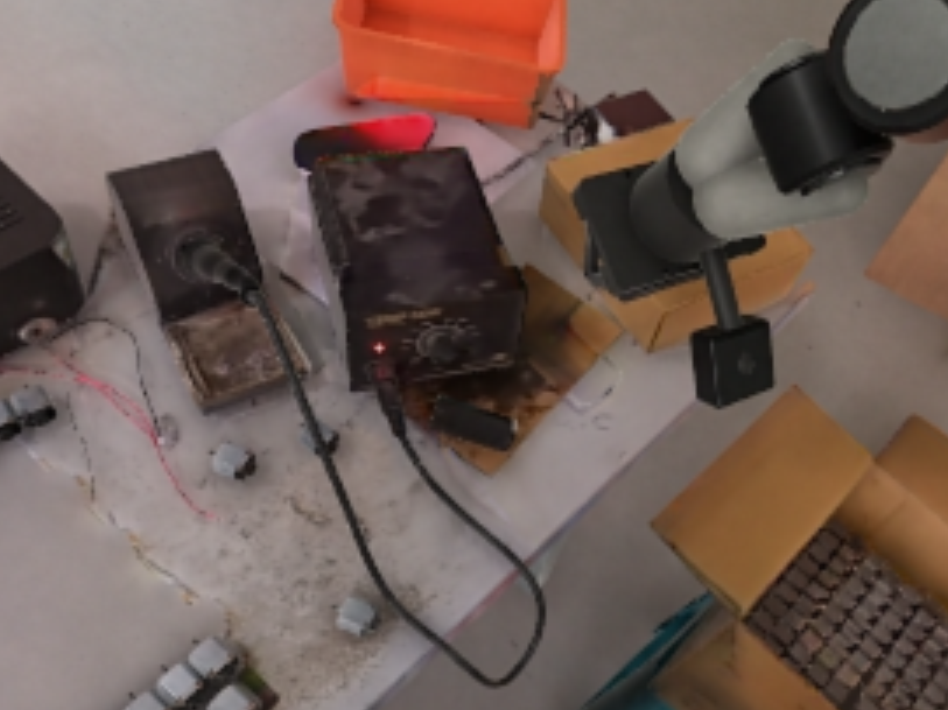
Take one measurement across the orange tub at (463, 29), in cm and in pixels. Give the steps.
Real span ≈ 18.4 cm
Edges: (332, 4), (566, 56)
Apparent span = √((566 − 332)² + (56 − 4)²) = 240 px
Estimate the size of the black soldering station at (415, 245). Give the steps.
Real span ≈ 16.1 cm
Edges: (392, 150), (447, 377)
Apparent span = √((447 − 392)² + (377 − 150)²) = 234 px
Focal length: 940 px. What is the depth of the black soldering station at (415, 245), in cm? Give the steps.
Depth = focal length × real span / apparent span = 940 × 16.1 / 234 = 64.7 cm
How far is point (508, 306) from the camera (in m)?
0.605
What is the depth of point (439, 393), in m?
0.647
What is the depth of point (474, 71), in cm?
75.3
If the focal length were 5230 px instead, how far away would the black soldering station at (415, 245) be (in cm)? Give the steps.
Depth = focal length × real span / apparent span = 5230 × 16.1 / 234 = 359.8 cm
